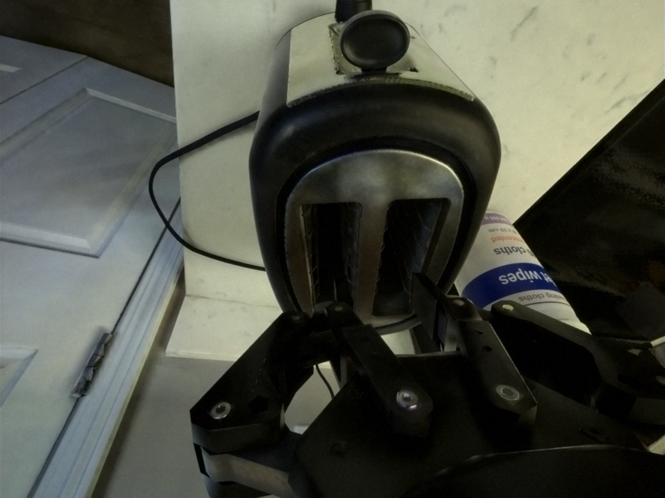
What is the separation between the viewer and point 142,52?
1015 mm

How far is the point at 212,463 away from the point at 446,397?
64 mm

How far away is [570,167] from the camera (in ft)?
1.240

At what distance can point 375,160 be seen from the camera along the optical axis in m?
0.143

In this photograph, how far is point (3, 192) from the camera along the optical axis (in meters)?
0.567

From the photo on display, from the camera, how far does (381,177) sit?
0.494 feet

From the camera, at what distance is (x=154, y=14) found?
0.941 meters

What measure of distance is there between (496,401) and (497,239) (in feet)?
1.184

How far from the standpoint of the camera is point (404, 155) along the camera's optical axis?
0.142 meters

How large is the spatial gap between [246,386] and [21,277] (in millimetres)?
640

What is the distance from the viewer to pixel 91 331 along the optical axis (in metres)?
0.471

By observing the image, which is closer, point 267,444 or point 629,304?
point 267,444

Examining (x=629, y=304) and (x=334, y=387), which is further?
(x=629, y=304)

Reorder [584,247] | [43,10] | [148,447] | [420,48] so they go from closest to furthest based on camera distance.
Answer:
[420,48]
[148,447]
[584,247]
[43,10]

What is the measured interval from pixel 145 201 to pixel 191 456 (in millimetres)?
549

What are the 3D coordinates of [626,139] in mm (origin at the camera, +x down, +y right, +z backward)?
(-135, 363, -353)

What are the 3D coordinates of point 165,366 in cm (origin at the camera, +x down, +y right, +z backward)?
(19.6, -27.7, -47.5)
